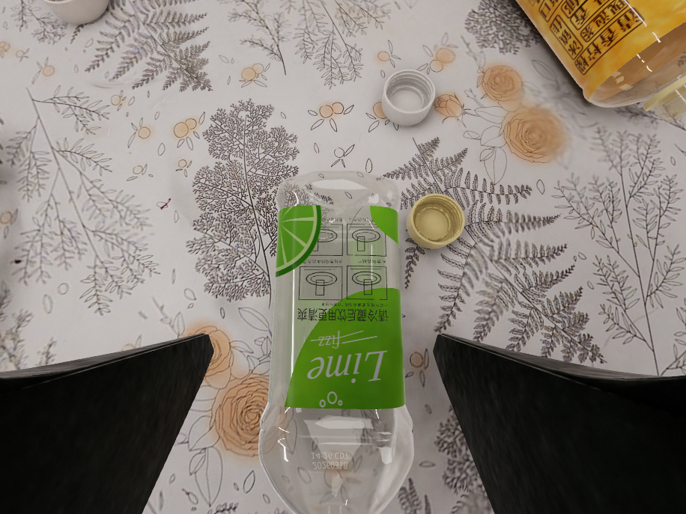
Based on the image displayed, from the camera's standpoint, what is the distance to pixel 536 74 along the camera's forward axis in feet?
0.68

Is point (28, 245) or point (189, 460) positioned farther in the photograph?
point (28, 245)

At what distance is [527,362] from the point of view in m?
0.07

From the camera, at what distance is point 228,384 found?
16.4 centimetres

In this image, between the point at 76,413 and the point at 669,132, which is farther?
the point at 669,132

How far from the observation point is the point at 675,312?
0.579 feet

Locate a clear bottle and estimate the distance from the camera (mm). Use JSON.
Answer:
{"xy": [340, 424], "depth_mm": 106}

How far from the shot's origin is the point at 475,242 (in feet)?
0.60

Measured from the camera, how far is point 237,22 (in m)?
0.21

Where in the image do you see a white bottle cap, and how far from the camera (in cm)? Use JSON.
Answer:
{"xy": [74, 0], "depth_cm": 19.5}

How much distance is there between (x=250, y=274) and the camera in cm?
17.6

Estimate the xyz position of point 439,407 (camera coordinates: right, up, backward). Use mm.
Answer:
(51, -80, -164)

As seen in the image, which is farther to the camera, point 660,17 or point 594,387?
point 660,17

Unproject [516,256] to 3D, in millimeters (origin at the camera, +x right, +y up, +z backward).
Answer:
(102, 1, -181)

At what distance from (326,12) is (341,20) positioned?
0.52 inches

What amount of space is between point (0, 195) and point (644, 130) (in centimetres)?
41.5

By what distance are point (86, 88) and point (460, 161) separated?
258mm

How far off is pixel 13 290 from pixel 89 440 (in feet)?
0.58

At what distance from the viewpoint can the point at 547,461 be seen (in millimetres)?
66

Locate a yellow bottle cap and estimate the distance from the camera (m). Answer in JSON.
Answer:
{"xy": [427, 220], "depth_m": 0.183}
